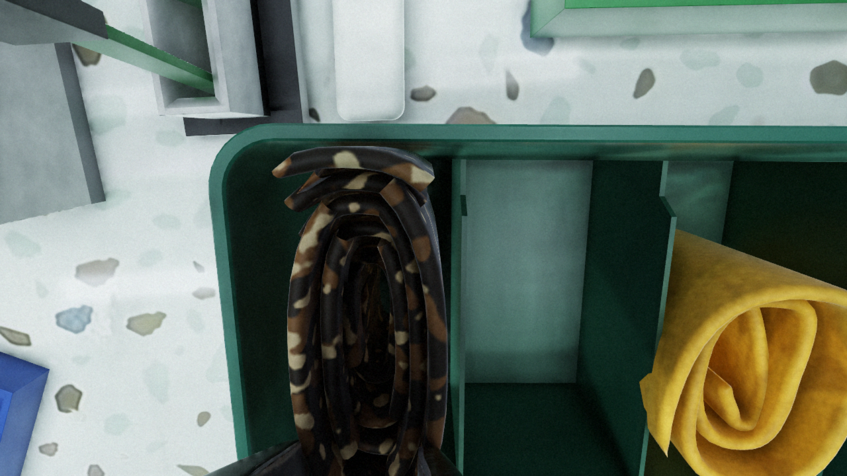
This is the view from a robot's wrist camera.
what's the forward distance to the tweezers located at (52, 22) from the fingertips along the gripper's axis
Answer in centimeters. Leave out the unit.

0.7

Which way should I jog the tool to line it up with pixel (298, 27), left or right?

left

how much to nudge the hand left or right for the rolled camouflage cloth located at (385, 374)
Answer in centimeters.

right: 0.3

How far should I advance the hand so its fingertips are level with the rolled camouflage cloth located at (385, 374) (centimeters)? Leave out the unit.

2.2

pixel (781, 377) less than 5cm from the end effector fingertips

no

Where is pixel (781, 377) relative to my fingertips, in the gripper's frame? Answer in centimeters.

right: 12.2, down: 1.0, forward: 2.8

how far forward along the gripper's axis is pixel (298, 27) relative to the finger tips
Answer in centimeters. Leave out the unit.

11.8

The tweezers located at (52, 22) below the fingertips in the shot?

no

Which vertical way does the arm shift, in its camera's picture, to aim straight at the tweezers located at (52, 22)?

up

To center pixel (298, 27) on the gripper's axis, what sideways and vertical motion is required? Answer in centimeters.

left: 3.5, up: 8.3

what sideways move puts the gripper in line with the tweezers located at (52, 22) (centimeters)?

left: 4.7

